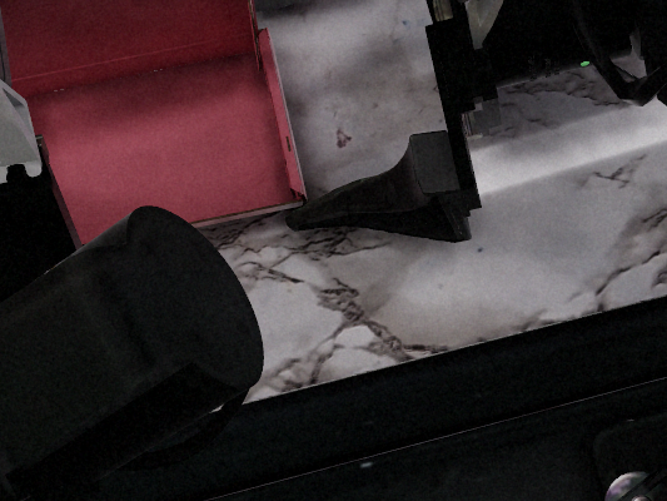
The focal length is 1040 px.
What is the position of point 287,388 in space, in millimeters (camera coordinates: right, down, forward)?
(-21, 63, 471)

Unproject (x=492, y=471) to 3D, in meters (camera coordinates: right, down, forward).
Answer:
(0.071, 0.099, 0.466)

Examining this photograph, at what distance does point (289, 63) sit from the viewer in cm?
49.5

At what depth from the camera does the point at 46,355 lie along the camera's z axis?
0.252 m

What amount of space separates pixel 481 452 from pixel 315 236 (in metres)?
0.124

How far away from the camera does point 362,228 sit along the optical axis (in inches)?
19.01

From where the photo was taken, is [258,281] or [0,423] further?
[258,281]

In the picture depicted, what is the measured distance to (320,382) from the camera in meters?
0.472

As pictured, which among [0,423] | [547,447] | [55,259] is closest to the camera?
[0,423]

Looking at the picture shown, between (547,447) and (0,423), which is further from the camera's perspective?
(547,447)

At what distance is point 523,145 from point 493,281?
6.6 cm

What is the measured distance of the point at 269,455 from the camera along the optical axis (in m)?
0.483

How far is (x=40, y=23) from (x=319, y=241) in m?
0.155

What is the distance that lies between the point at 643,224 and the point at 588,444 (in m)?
0.106

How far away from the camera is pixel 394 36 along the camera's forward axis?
0.498 meters

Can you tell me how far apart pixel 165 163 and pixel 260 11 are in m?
0.085

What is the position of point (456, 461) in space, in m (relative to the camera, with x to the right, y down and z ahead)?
(0.055, 0.095, 0.467)

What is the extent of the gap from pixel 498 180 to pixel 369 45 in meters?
0.089

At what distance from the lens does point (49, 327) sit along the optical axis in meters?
0.252

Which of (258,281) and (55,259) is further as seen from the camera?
(258,281)

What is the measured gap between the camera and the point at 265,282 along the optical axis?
1.570ft

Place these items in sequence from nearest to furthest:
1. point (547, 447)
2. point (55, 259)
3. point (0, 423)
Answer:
point (0, 423) → point (55, 259) → point (547, 447)

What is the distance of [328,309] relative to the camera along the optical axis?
477 mm
